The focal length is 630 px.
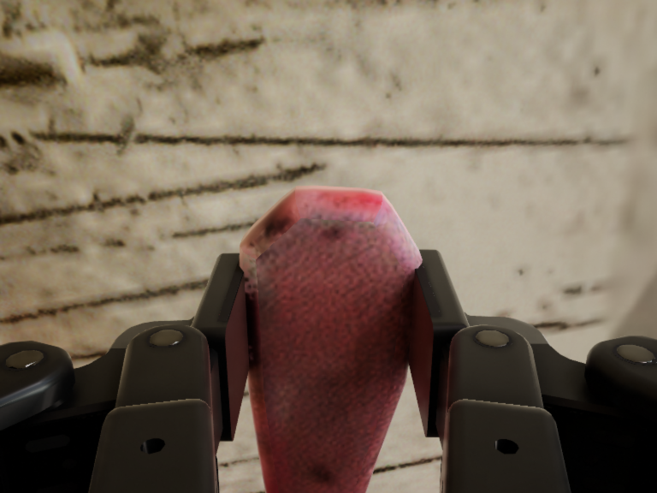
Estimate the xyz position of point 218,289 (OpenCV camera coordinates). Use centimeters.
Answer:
(-2.0, 0.8, 11.5)

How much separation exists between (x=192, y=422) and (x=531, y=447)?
0.04m

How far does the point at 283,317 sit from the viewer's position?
4.93 inches

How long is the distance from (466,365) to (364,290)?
0.130 ft

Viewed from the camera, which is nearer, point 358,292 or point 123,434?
point 123,434

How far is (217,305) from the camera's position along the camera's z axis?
4.29 inches

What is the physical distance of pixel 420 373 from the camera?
115mm

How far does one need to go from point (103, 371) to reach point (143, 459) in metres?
0.04

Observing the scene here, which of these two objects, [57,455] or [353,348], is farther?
[353,348]

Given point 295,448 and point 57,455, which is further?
point 295,448

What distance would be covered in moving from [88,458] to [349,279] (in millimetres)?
56

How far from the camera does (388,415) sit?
13.4 centimetres

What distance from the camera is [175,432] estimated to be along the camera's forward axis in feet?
0.22

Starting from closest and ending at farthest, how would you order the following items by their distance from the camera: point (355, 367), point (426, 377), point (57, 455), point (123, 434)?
point (123, 434), point (57, 455), point (426, 377), point (355, 367)

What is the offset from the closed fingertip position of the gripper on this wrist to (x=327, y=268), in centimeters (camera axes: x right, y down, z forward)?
(0.0, -0.6, -1.9)

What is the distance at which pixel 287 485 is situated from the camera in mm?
139

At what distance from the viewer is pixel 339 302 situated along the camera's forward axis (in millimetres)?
124

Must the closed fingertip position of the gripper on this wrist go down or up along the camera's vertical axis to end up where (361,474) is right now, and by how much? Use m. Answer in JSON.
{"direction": "down", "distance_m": 0.040}

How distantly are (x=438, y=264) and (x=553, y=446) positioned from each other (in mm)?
62

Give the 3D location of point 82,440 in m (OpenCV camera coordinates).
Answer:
(-0.034, 0.027, 0.087)

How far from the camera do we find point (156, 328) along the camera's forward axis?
0.315 feet

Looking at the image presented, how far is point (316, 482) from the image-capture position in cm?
13.9

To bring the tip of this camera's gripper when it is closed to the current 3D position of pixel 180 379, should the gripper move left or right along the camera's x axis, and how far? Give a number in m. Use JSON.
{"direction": "left", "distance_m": 0.019}

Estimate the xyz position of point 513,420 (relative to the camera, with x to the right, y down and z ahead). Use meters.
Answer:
(0.020, 0.019, 0.068)

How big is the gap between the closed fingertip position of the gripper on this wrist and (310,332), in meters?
0.02

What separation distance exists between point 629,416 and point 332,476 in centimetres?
7.2

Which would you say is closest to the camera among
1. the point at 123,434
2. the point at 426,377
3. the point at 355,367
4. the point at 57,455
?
the point at 123,434
